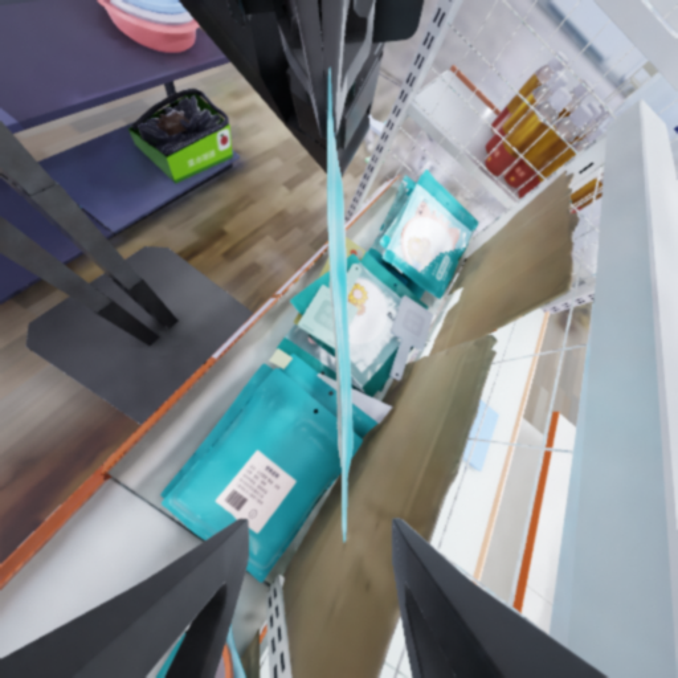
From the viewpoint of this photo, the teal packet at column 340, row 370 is 0.095 m away.
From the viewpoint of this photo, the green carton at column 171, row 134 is 1.223 m away.
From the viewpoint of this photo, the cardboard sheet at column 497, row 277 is 0.431 m away.
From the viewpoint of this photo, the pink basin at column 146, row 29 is 0.897 m away.
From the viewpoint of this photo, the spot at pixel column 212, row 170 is 1.435 m away.
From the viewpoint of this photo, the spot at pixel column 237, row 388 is 0.406 m away.
